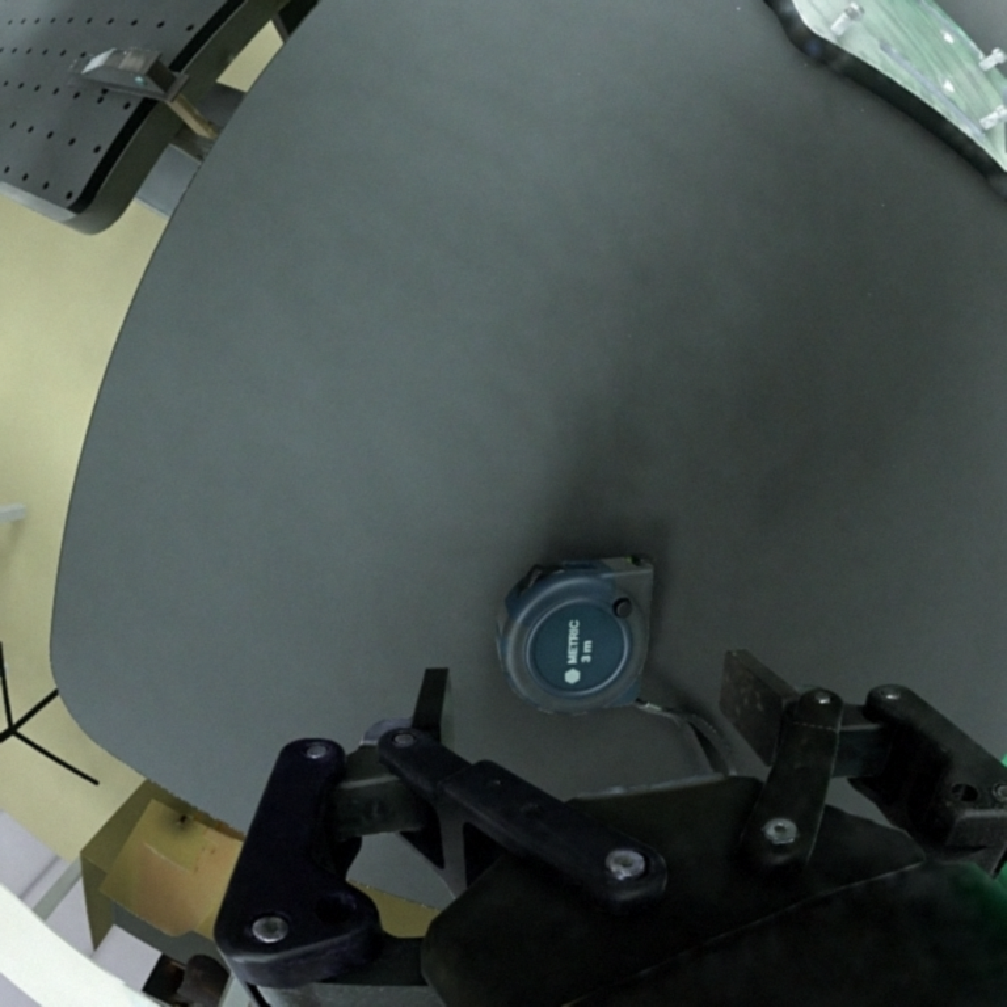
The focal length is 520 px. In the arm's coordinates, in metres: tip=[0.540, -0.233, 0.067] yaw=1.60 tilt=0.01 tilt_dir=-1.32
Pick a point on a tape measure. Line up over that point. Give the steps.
Tape measure: pixel (590, 624)
Where the gripper would land: (570, 639)
Error right in the picture ≈ 0.007 m
Error up in the picture ≈ 0.006 m
Picture right, in the arm's axes = (cos(yaw), sin(yaw)) = (cos(1.60), sin(1.60)) = (-0.029, 1.000)
Picture up, in the arm's axes = (-sin(yaw), cos(yaw)) = (-1.000, -0.029)
Move = error right × picture right + error up × picture up = 0.007 × (-0.029, 1.000) + 0.006 × (-1.000, -0.029) = (-0.006, 0.007) m
Goal = tip + move = (0.540, -0.233) + (-0.006, 0.007) = (0.534, -0.226) m
Length of the move = √((-0.006)² + 0.007²) = 0.009 m
Lined up already (within 0.02 m)? 0.009 < 0.02, so yes
